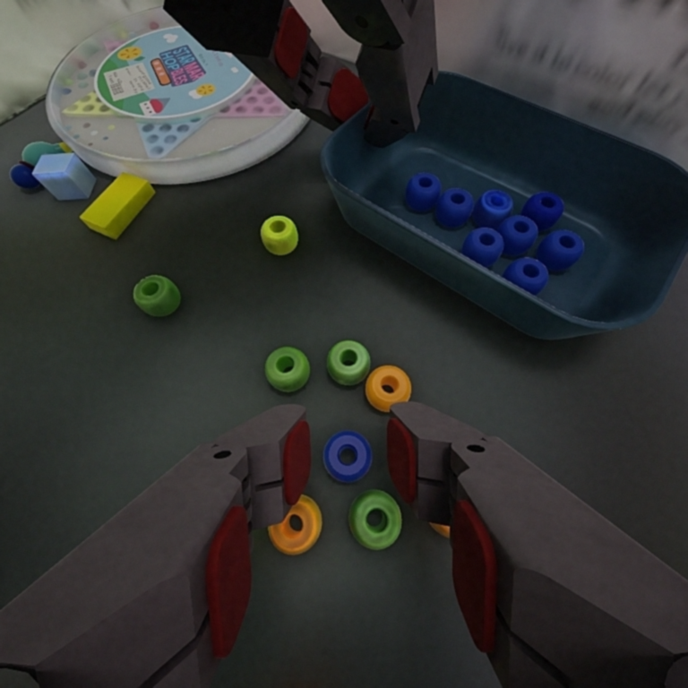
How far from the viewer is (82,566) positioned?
0.207 feet

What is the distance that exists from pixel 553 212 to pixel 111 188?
0.363 m

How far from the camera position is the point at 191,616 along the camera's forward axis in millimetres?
65

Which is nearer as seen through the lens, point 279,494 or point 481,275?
point 279,494

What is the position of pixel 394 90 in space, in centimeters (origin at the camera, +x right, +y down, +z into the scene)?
(2.7, -13.7, 16.9)

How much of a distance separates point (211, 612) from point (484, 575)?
2.44 inches

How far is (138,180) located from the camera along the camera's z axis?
0.902 ft

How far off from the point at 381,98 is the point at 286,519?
0.793 ft

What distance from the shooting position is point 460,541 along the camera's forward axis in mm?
85

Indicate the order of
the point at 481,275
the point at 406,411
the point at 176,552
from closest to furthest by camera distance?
the point at 176,552 < the point at 406,411 < the point at 481,275

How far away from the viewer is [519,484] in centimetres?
8.7

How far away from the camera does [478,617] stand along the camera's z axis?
7.4 centimetres

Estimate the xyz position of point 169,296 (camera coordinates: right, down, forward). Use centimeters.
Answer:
(-12.4, -3.3, 22.4)

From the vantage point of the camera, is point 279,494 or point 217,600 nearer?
point 217,600

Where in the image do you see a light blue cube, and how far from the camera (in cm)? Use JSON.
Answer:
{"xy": [71, 185], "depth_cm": 27.2}

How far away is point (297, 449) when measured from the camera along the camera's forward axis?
135 mm

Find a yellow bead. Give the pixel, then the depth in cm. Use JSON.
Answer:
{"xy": [277, 243], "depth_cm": 24.0}

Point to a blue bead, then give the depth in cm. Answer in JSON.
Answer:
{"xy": [345, 474], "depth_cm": 17.2}

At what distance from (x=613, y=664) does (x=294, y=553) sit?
5.50 inches

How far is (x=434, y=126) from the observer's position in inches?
11.24

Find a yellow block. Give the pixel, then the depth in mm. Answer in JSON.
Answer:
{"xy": [128, 203], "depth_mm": 265}
